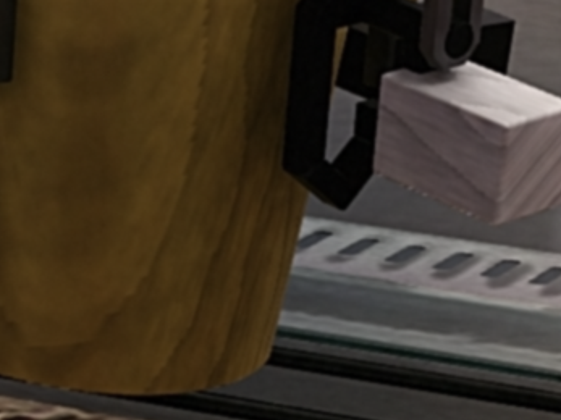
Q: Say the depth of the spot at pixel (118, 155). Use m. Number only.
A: 0.478
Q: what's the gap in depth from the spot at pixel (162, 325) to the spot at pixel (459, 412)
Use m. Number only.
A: 0.242
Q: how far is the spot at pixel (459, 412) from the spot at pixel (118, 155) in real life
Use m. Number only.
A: 0.260
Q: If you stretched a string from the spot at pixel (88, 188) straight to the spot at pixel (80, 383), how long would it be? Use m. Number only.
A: 0.024
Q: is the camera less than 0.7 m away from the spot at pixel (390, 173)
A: Yes
